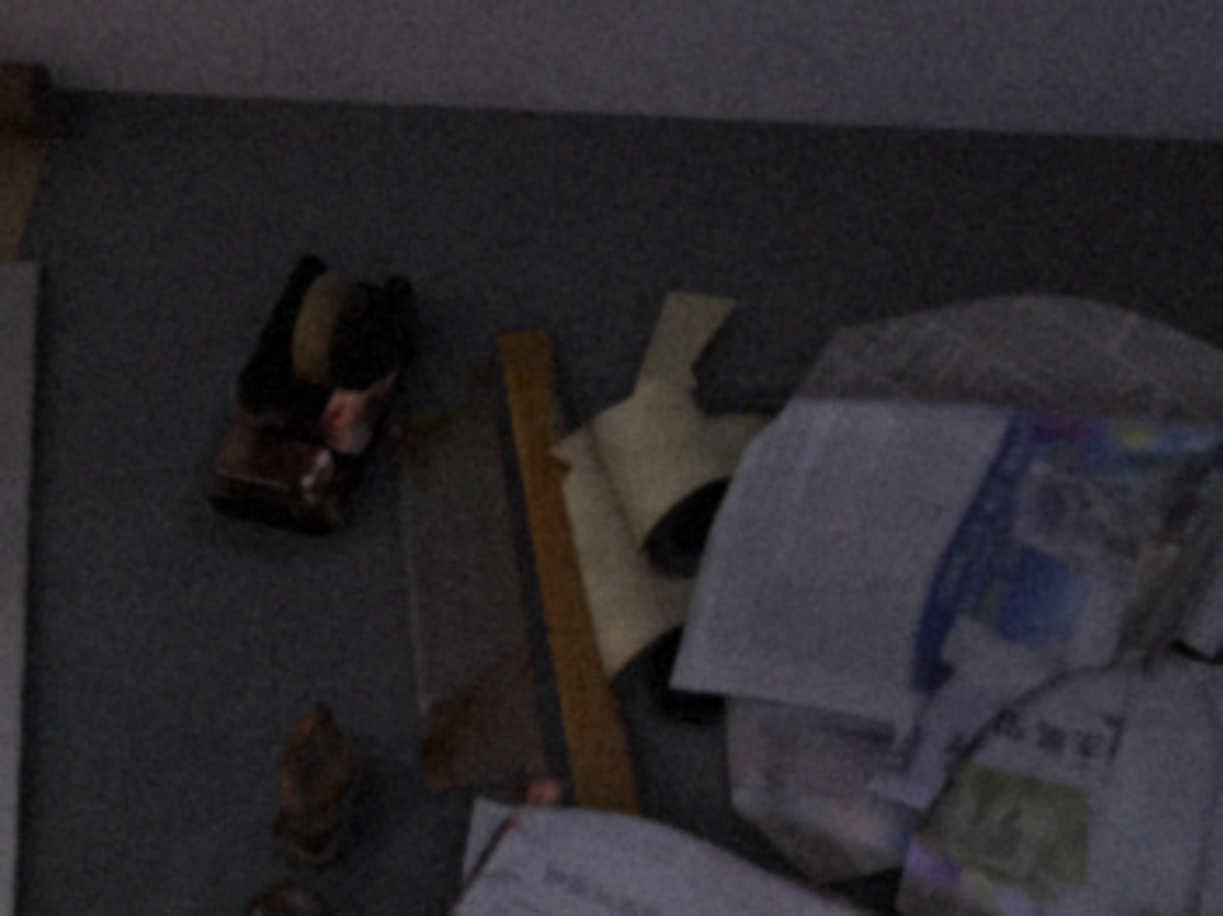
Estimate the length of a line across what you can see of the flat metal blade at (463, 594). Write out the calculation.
True span ≈ 5.5 cm
Endpoints: (408, 603), (518, 587)
Span in pixels = √((518 − 408)² + (603 − 587)²) = 111 px
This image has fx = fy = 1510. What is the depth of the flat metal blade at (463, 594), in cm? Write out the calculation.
Depth = focal length × true span ÷ span in pixels = 1510 × 5.5 ÷ 111 = 74.8 cm
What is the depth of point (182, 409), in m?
0.799
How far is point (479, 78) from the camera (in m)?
0.925
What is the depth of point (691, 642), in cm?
73.3
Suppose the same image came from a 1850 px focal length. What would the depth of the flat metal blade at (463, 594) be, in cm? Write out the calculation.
Depth = focal length × true span ÷ span in pixels = 1850 × 5.5 ÷ 111 = 91.7 cm
